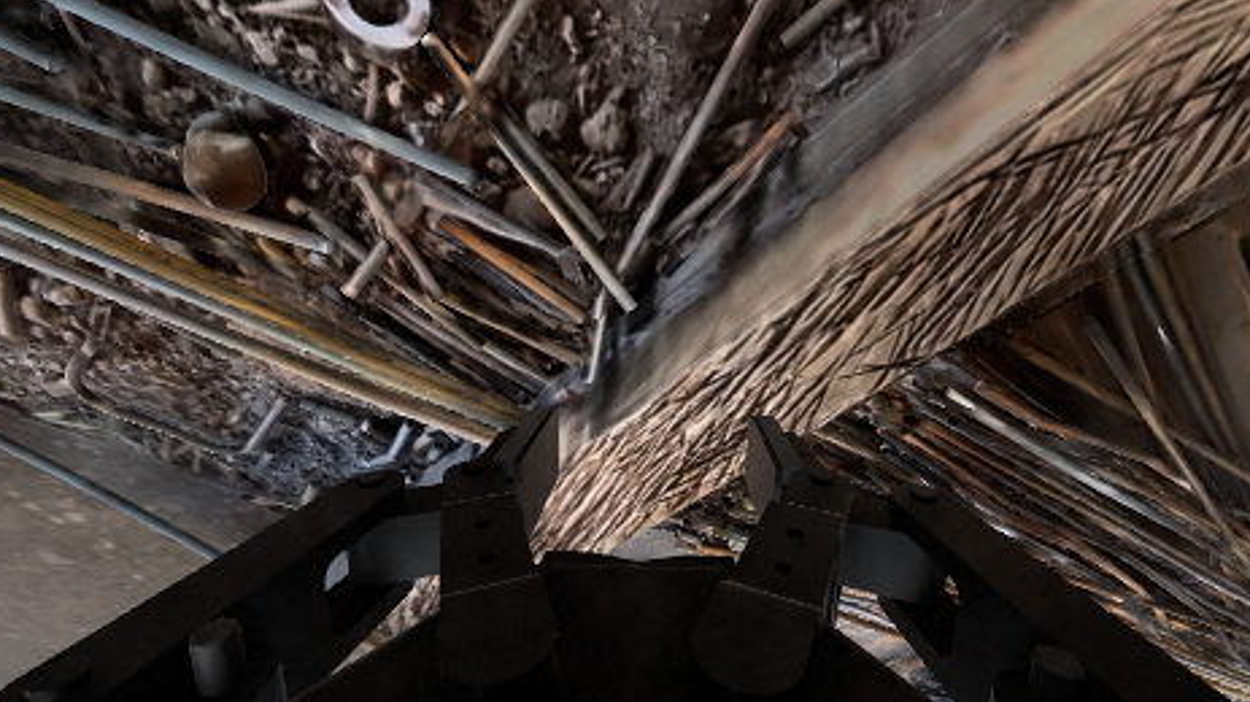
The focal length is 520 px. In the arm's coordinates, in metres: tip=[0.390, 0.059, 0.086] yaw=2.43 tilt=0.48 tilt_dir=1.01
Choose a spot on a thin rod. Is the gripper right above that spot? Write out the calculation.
Thin rod: at (735, 168)
Going straight down, the gripper lands at: (641, 244)
Offset right in the picture ~ 0.044 m
Offset up in the picture ~ 0.030 m
Picture right, in the arm's axes = (cos(yaw), sin(yaw)) = (cos(2.43), sin(2.43)) = (-0.757, 0.653)
Picture up, in the arm's axes = (-sin(yaw), cos(yaw)) = (-0.653, -0.757)
Move = offset right * picture right + offset up * picture up = 0.044 * (-0.757, 0.653) + 0.030 * (-0.653, -0.757) = (-0.053, 0.006) m
Goal = tip + move = (0.390, 0.059) + (-0.053, 0.006) = (0.337, 0.065) m
Length of the move = sqrt((-0.053)**2 + 0.006**2) = 0.053 m
Lined up (within 0.02 m)? 0.053 >= 0.02, so no
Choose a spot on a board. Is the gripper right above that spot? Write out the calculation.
Board: at (1194, 292)
Going straight down, the gripper lands at: (641, 244)
Offset right in the picture ~ 0.285 m
Offset up in the picture ~ -0.032 m
Picture right, in the arm's axes = (cos(yaw), sin(yaw)) = (cos(2.43), sin(2.43)) = (-0.757, 0.653)
Picture up, in the arm's axes = (-sin(yaw), cos(yaw)) = (-0.653, -0.757)
Move = offset right * picture right + offset up * picture up = 0.285 * (-0.757, 0.653) + (-0.032) * (-0.653, -0.757) = (-0.195, 0.210) m
Goal = tip + move = (0.390, 0.059) + (-0.195, 0.210) = (0.195, 0.269) m
Length of the move = sqrt((-0.195)**2 + 0.210**2) = 0.287 m
Lined up (within 0.02 m)? 0.287 >= 0.02, so no
